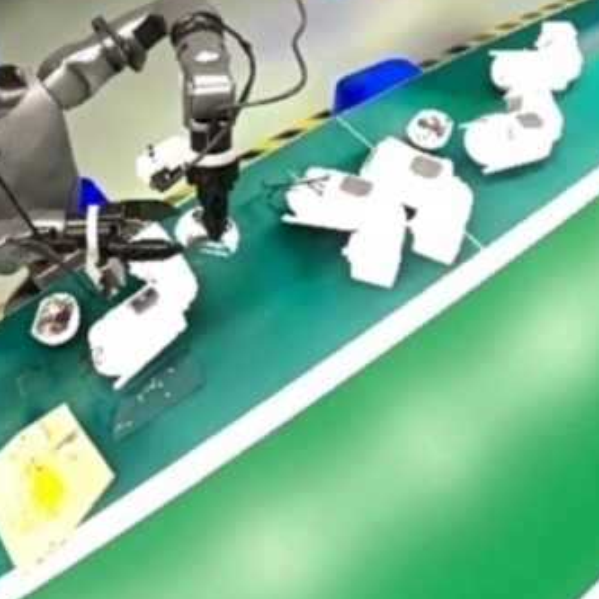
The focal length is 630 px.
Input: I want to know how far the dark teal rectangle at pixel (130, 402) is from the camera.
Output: About 820 millimeters
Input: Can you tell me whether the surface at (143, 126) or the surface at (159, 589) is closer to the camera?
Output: The surface at (159, 589)
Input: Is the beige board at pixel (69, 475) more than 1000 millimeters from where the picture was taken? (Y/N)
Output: N
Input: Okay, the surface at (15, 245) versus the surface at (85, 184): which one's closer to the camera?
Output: The surface at (15, 245)
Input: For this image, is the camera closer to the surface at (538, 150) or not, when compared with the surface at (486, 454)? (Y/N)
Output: N
